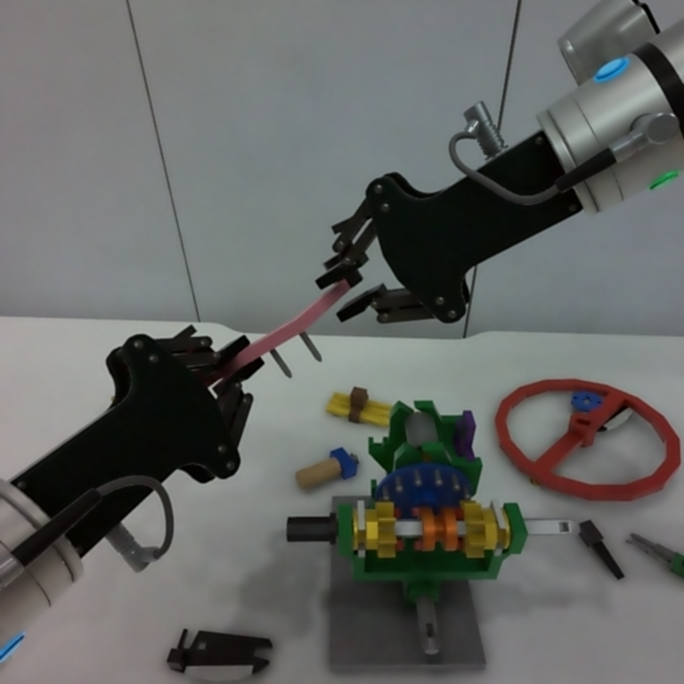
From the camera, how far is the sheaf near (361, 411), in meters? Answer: 0.544 metres
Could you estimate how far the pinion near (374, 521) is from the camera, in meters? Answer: 0.316 metres
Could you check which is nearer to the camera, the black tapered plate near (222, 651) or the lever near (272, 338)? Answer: the lever
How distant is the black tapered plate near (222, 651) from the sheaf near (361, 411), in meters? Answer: 0.267 metres
